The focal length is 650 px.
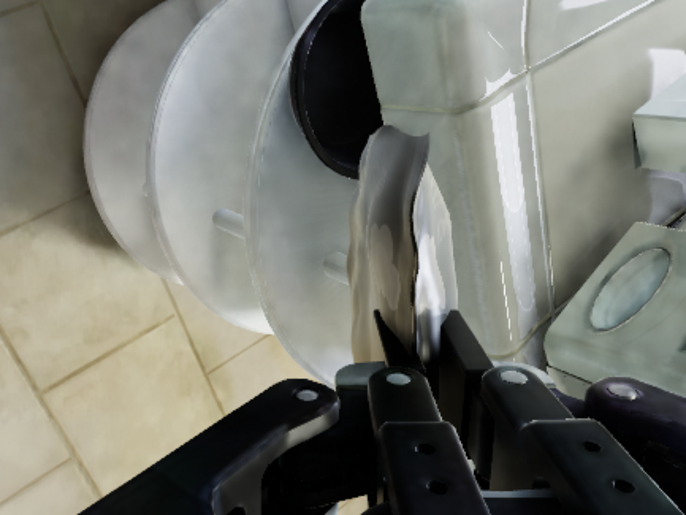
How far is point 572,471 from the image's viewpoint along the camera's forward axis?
93 mm

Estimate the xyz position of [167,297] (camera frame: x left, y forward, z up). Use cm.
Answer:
(35.4, 127.0, -8.0)

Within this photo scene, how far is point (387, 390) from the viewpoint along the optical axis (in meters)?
0.121

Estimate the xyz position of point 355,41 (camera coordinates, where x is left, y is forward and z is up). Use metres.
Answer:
(-0.012, 0.659, 0.216)

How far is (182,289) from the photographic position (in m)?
1.288

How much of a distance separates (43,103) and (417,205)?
1071mm

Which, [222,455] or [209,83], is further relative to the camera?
[209,83]

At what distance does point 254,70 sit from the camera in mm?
893

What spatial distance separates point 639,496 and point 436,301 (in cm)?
7.2

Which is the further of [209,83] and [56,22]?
[56,22]

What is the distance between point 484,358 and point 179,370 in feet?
4.141

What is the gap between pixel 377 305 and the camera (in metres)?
0.170

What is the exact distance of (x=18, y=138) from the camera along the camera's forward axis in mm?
1030

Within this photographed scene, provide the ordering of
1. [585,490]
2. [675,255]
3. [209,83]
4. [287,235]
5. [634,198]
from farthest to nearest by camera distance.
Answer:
[209,83]
[287,235]
[634,198]
[675,255]
[585,490]

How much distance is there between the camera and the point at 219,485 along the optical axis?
0.309 ft

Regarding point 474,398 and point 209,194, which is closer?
point 474,398

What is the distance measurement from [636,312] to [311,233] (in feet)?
1.238

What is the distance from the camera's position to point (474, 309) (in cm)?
38.9

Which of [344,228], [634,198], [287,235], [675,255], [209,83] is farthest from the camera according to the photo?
[209,83]

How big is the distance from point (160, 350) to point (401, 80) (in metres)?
1.067

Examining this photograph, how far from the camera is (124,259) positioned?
1.194m

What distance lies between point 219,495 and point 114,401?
126.4 centimetres

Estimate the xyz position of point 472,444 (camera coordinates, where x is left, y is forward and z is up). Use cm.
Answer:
(-2.7, 13.5, -3.9)
